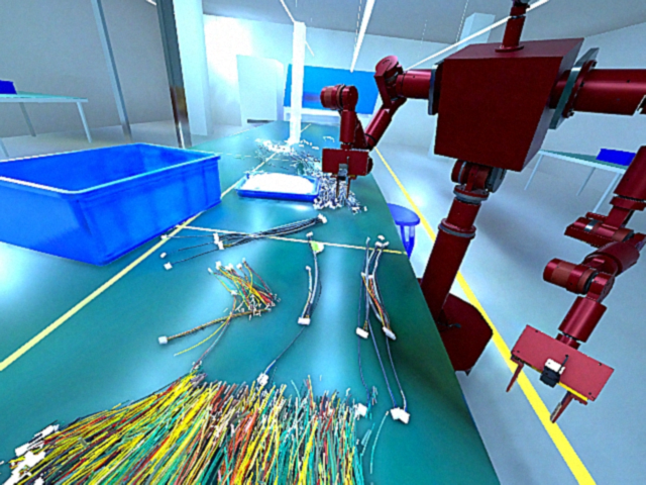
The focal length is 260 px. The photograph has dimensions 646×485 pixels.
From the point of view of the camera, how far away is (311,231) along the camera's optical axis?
80.2cm

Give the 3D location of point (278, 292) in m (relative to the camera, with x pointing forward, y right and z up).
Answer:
(0.557, -0.096, -0.107)

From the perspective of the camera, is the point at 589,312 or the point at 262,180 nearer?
the point at 589,312

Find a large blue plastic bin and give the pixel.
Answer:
[145,184]

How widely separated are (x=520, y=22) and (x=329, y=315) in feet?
2.85

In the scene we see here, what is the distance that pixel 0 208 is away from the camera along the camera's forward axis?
0.56 metres

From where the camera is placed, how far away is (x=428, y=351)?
0.46m

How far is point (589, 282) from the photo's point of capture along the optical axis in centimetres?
53.9

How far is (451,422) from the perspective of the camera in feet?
1.17

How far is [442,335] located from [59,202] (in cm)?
135.8

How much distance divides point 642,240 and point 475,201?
425 mm

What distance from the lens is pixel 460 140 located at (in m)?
0.87

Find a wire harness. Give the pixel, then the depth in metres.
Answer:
(305, 321), 0.481 metres

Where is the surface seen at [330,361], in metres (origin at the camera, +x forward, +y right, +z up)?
(0.421, 0.012, -0.193)

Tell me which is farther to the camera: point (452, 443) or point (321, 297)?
point (321, 297)

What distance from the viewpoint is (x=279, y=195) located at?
3.388 feet

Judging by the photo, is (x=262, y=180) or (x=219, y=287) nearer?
(x=219, y=287)

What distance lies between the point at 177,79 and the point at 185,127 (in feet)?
0.90

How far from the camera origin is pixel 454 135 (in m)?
0.88
